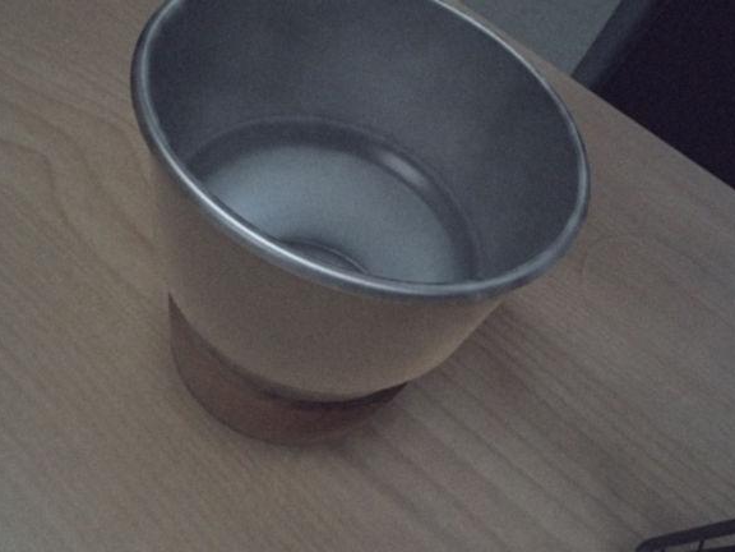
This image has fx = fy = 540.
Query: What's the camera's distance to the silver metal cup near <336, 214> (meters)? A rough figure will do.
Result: 0.16 metres.
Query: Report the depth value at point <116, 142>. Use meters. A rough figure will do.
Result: 0.17 metres.
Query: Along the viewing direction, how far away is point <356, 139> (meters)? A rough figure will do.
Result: 0.14 metres.
